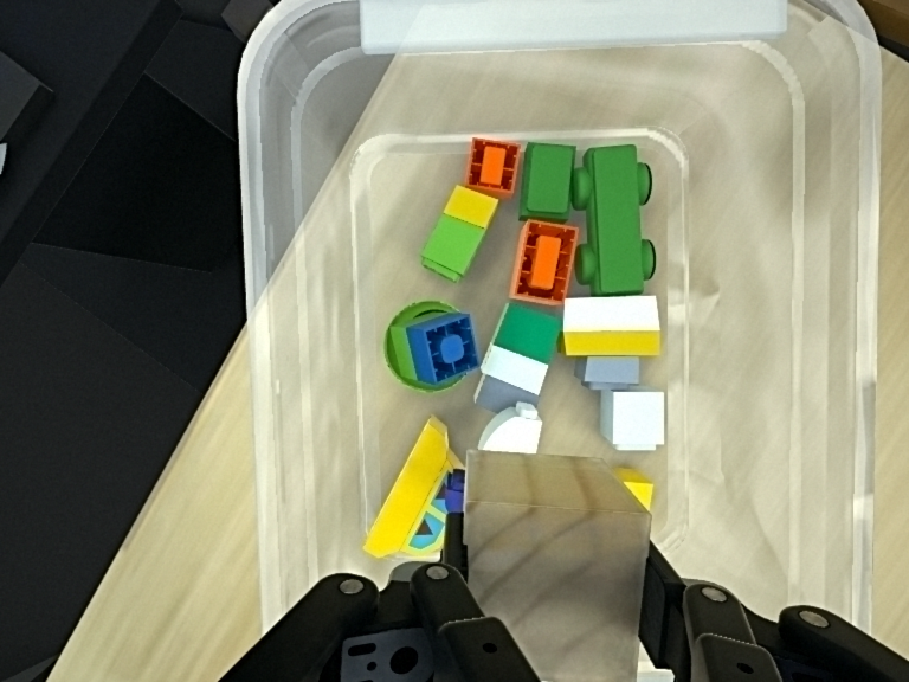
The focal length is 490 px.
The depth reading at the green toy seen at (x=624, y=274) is 31.3 cm.
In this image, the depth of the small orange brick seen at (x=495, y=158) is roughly 32.4 cm.
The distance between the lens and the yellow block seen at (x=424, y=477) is 32.5 cm.
